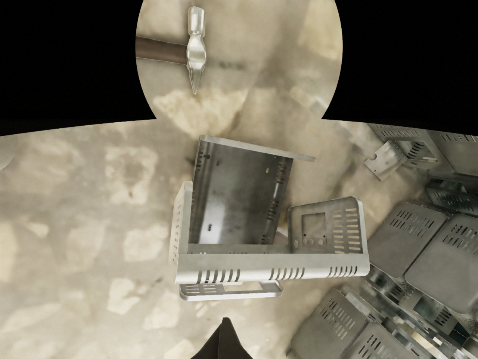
Q1. How far off are the gripper fingertips from the hammer at pixel (172,51)?
A1. 36.4 cm, roughly.

Q2. Identify whether the grey metal chassis at pixel (328,265) is left or right of the gripper in the image.
A2. The grey metal chassis at pixel (328,265)? right.

Q3. What lateral offset separates the spot at pixel (326,253) from the gripper's fingertips?
A3. 15.6 cm to the right, roughly.

Q4. gap between jaw tips and the spot at pixel (236,250)?
A4. Approximately 32.6 cm.

